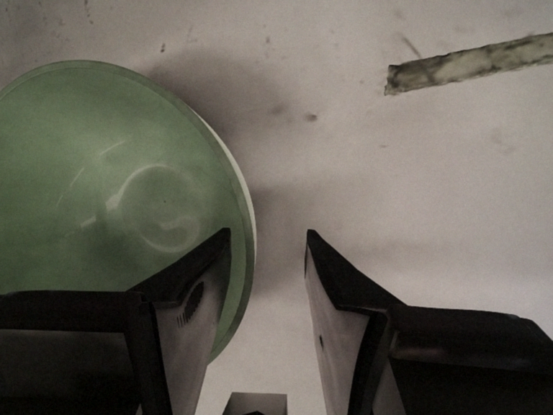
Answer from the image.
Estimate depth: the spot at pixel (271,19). Roughly 155 millimeters.
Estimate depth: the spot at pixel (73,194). Roughly 181 millimeters.
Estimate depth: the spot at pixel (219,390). Roughly 204 millimeters.
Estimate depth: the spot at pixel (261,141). Roughly 167 millimeters.
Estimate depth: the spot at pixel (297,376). Roughly 189 millimeters.
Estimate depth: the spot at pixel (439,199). Roughly 153 millimeters.
